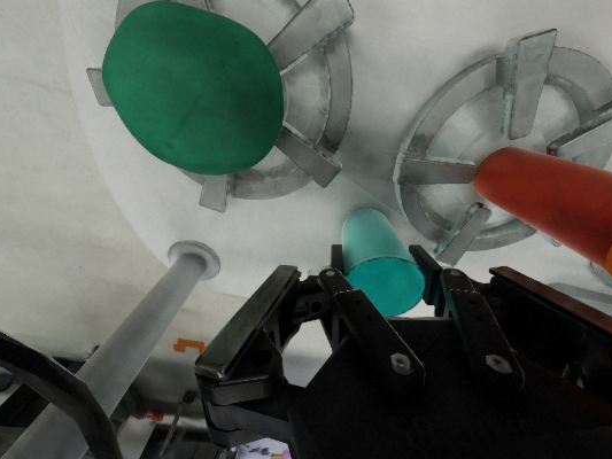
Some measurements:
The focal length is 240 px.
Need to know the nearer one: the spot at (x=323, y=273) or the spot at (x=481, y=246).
spot at (x=323, y=273)
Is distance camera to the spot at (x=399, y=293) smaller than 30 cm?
Yes.
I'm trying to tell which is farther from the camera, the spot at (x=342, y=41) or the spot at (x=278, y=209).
spot at (x=278, y=209)
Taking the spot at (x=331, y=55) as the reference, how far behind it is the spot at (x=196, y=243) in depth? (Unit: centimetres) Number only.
8.3
